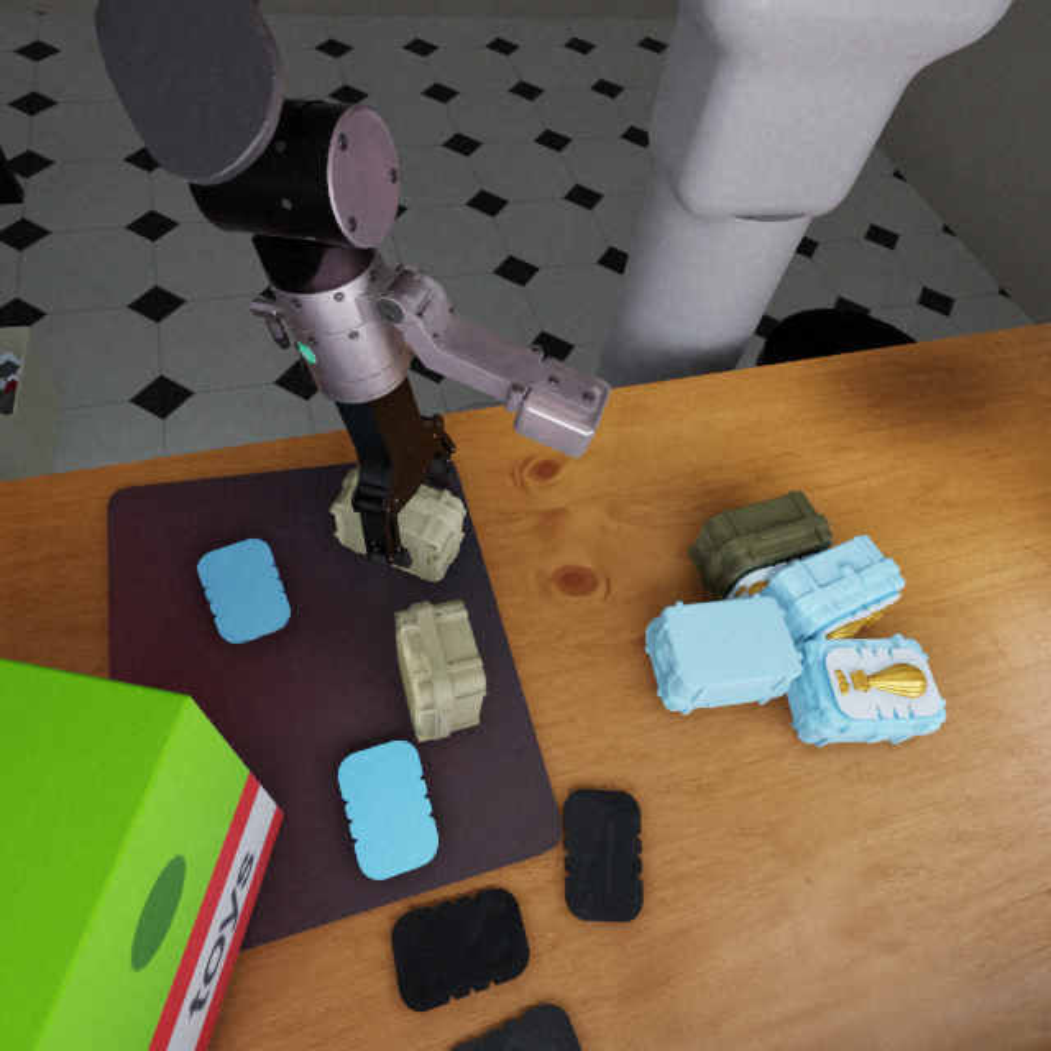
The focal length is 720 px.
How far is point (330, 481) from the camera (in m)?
0.604
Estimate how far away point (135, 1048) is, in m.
0.291
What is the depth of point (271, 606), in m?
0.522
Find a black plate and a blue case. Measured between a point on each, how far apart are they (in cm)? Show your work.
Black plate: at (610, 866), depth ~ 46.8 cm
Blue case: at (715, 667), depth ~ 50.0 cm
Offset across the image ~ 14.4 cm
Depth offset = 50.0 - 46.8 = 3.2 cm
Straight-line distance = sqrt(offset across the image**2 + depth offset**2) = sqrt(14.4**2 + 3.2**2) = 14.8 cm
